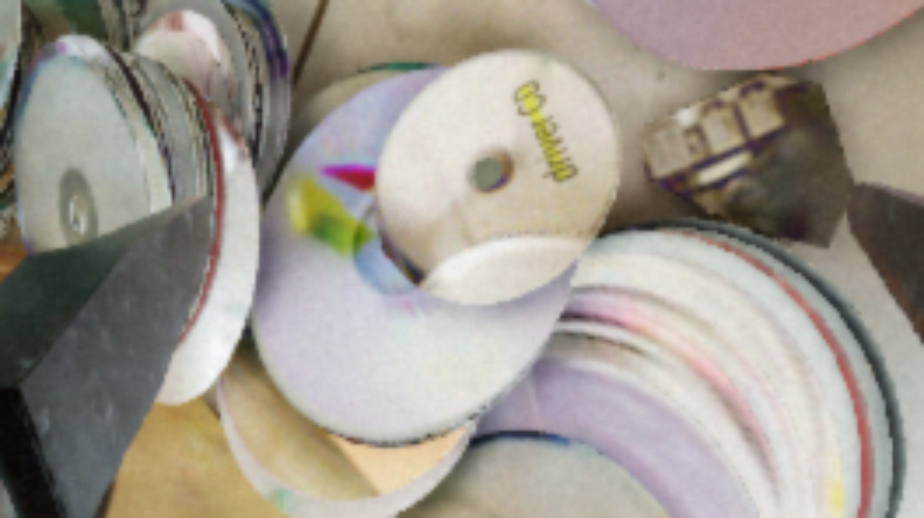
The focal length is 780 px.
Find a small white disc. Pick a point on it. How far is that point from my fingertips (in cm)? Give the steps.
Where the fingertips would meet: pixel (523, 176), depth ~ 13.5 cm
Small white disc: pixel (544, 218), depth ~ 21.9 cm
Ahead = object depth - fingertip depth = 21.9 - 13.5 = 8.4 cm
Right of the fingertips ~ 1.6 cm
Down from the fingertips ~ 0.0 cm
Distance = sqrt(ahead**2 + right**2 + down**2) = sqrt(8.4**2 + 1.6**2 + 0.0**2) = 8.6 cm
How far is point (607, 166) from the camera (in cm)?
21.3
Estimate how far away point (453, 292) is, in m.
0.227
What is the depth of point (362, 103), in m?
0.271
